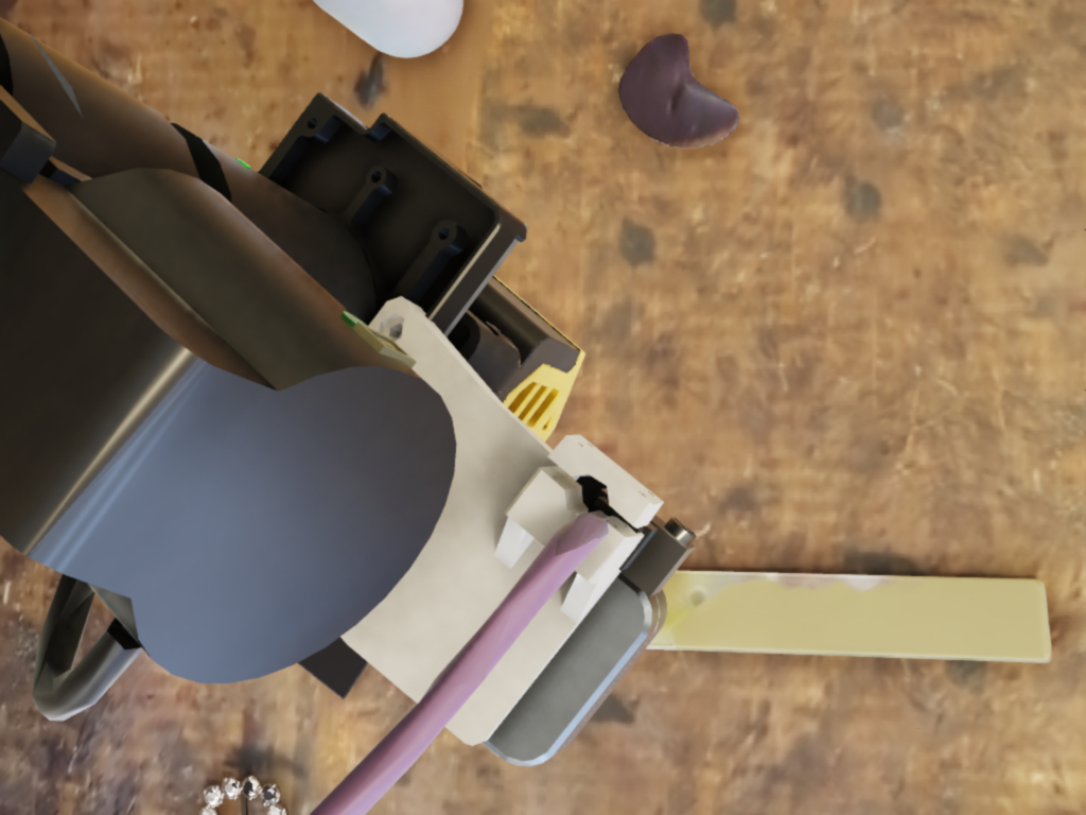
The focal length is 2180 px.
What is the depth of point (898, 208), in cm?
53.1
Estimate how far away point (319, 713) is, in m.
0.56
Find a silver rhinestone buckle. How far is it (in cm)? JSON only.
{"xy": [250, 782], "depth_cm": 56.5}
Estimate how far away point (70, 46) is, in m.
0.60
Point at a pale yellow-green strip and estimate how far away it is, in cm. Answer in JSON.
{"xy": [892, 606], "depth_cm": 51.9}
